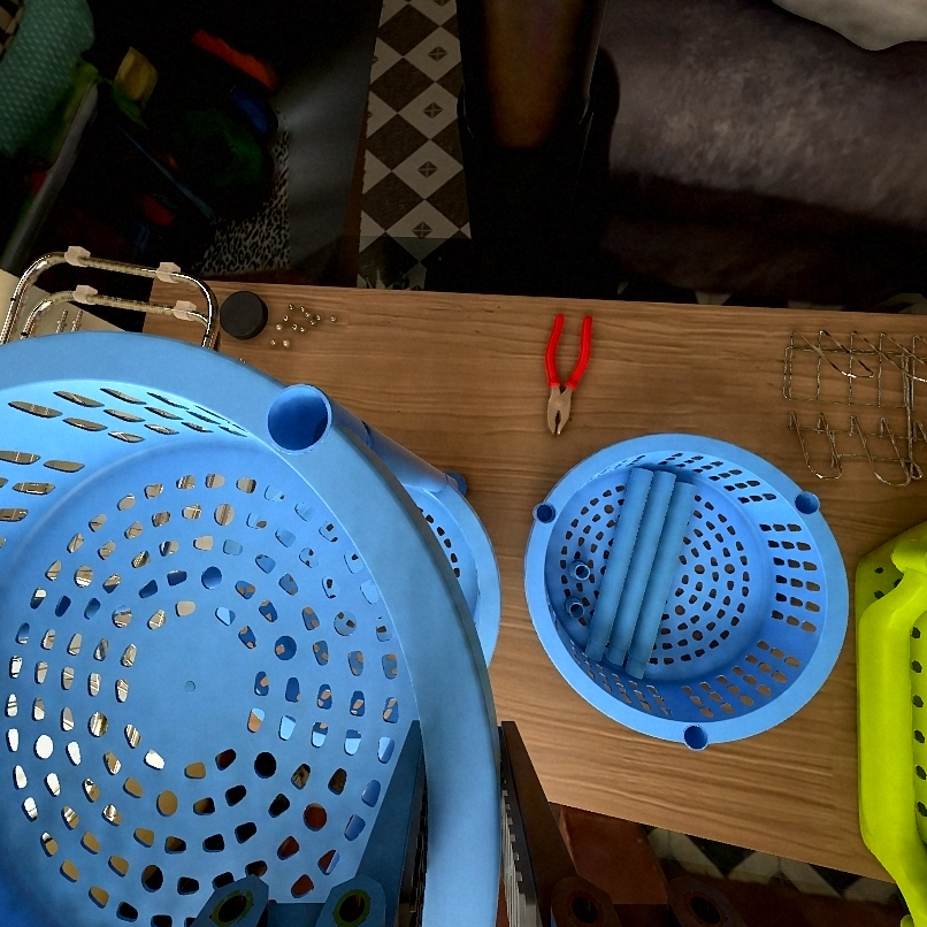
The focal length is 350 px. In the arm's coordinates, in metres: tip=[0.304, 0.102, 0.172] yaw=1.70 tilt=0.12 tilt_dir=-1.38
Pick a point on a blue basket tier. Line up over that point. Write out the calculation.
Blue basket tier: at (545, 598)
Spot straight below the gripper: (487, 600)
Gap right in the image: about 0.057 m
Gap up in the image: about -0.005 m
Image right, in the arm's axes = (cos(yaw), sin(yaw)) = (cos(1.70), sin(1.70)) = (-0.129, 0.992)
Image up, in the arm's axes = (-sin(yaw), cos(yaw)) = (-0.992, -0.129)
Move = gap right * image right + gap up * image up = 0.057 * (-0.129, 0.992) + (-0.005) * (-0.992, -0.129) = (-0.002, 0.057) m
New position = tip + move = (0.304, 0.102) + (-0.002, 0.057) = (0.302, 0.159) m
Length of the move = sqrt((-0.002)^2 + 0.057^2) = 0.057 m
Lined up already (within 0.02 m)? 0.057 >= 0.02, so no
